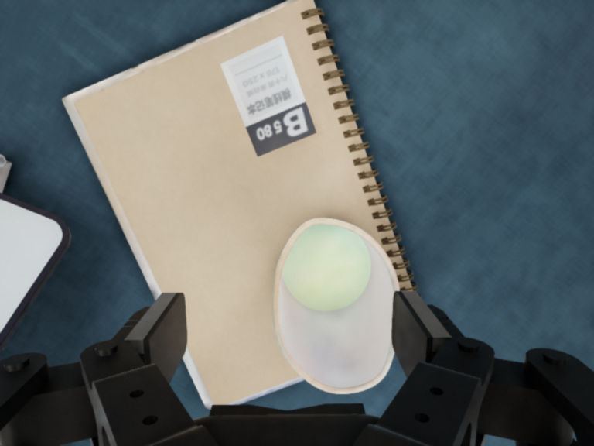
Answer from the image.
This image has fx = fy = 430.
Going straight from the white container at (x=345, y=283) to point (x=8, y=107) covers 9in.
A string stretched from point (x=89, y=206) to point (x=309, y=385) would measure 7in.
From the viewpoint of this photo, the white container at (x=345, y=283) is 10in away.
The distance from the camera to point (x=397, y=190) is 10in.
